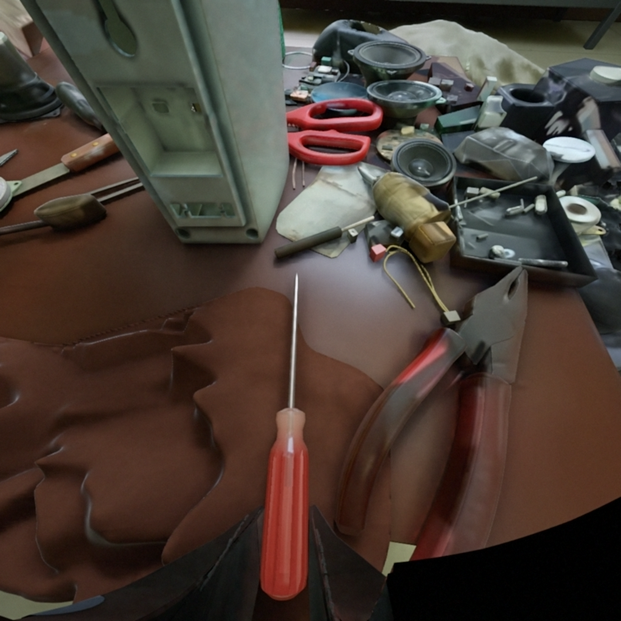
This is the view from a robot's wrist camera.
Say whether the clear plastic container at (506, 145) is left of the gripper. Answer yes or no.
No
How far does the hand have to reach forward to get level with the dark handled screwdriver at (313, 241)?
10.6 cm
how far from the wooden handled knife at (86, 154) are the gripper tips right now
33.6 cm
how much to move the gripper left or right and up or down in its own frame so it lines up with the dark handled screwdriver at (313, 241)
Right 1.2 cm, up 11.3 cm
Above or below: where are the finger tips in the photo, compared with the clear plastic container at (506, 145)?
Below
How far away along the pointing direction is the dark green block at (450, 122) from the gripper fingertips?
21.5 cm
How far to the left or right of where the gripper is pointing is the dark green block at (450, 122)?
Right 16.7 cm
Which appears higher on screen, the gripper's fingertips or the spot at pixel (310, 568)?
The gripper's fingertips
